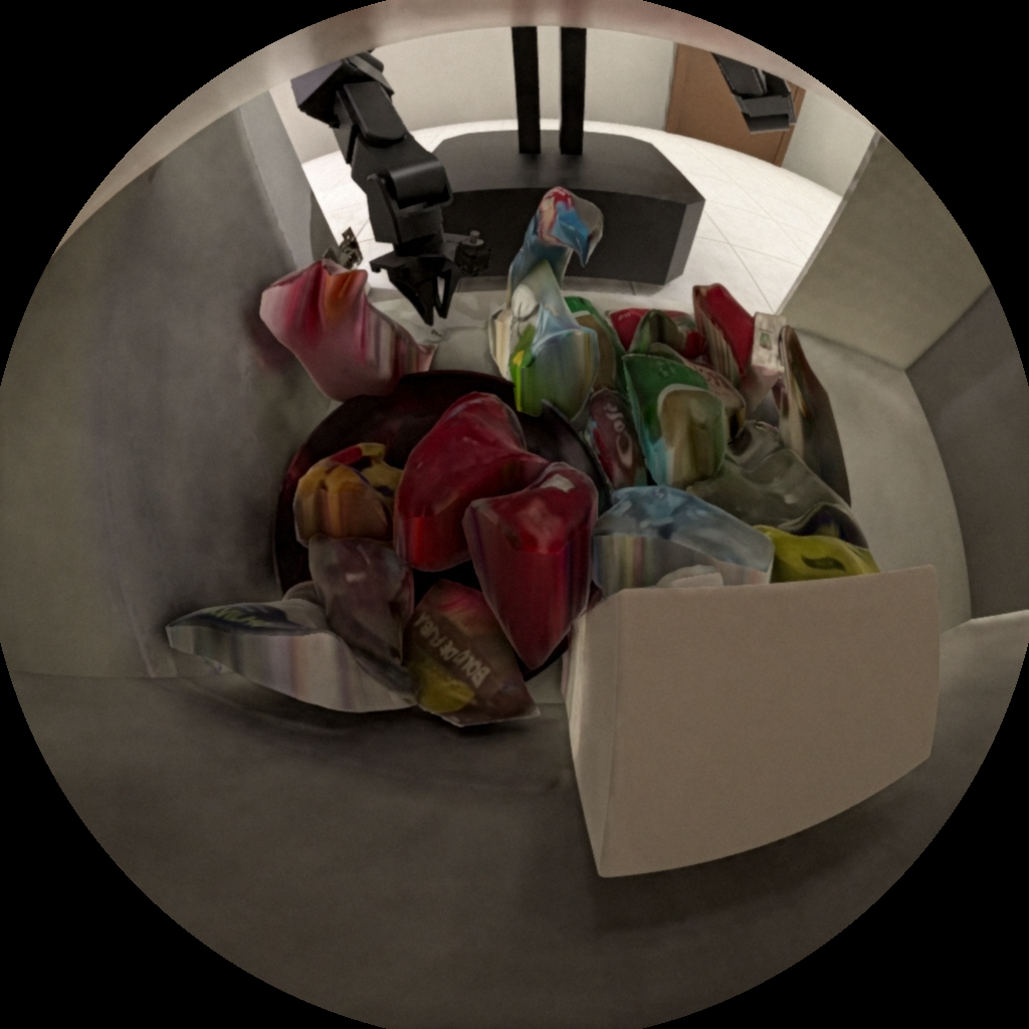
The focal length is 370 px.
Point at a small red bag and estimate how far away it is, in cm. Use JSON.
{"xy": [512, 550], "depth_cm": 19.4}
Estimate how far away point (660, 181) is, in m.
0.476
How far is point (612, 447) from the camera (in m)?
0.309
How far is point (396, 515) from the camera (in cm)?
28.1
